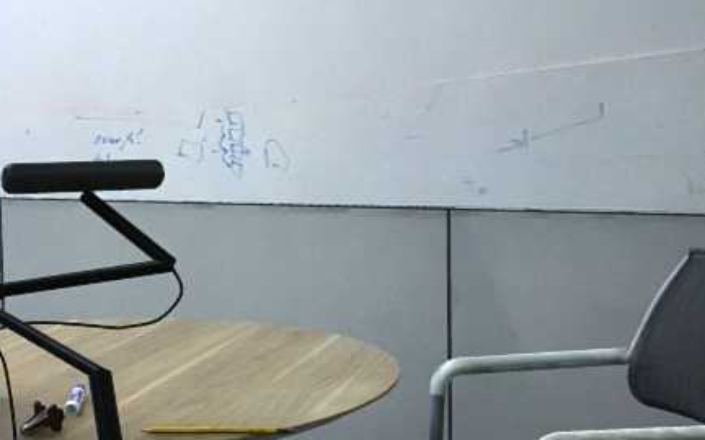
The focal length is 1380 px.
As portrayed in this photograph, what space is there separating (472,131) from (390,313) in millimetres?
392

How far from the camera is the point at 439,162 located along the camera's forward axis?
103.15 inches

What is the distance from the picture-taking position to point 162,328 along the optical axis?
239.8 centimetres

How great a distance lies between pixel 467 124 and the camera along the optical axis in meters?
2.594

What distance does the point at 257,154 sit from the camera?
274.8 centimetres

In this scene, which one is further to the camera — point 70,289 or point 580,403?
point 70,289

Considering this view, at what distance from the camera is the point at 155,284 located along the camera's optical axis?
2.862 m

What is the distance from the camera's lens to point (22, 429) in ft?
5.520

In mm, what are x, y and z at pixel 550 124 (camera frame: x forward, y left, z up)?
(2540, -362, 175)

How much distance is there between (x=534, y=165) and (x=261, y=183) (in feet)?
1.807

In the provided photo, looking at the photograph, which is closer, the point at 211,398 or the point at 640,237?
the point at 211,398

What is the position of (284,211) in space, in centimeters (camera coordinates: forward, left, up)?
(274.5, 13.5, 1.8)

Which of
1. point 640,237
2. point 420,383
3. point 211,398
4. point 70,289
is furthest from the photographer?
point 70,289

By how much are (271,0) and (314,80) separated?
18.0 centimetres

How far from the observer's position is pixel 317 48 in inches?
105.51

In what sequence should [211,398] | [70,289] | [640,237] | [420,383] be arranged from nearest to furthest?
1. [211,398]
2. [640,237]
3. [420,383]
4. [70,289]

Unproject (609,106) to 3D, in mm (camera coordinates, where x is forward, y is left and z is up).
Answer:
(2500, -462, 204)

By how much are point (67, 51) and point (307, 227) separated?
0.644m

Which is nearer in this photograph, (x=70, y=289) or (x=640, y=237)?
(x=640, y=237)

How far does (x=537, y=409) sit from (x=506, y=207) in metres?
0.383

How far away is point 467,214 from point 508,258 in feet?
0.368

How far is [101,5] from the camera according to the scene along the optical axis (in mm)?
2833

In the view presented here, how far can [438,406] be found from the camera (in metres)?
2.291
